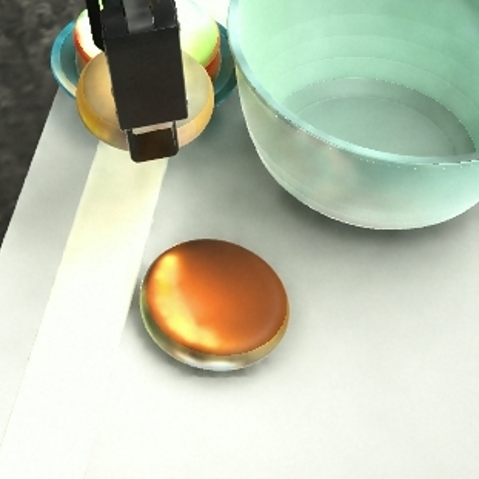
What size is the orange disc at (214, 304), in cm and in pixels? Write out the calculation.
Physical size ~ 6.5 cm
Edge pixels: (140, 304), (289, 304)
Size in pixels = 289 - 140 = 149 px
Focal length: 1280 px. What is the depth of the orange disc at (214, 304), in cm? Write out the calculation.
Depth = focal length * physical size / size in pixels = 1280 * 6.5 / 149 = 55.8 cm
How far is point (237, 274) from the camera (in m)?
0.562
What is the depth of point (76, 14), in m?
1.964
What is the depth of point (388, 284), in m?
0.581
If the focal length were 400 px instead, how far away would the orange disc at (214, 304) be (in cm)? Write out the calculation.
Depth = focal length * physical size / size in pixels = 400 * 6.5 / 149 = 17.4 cm
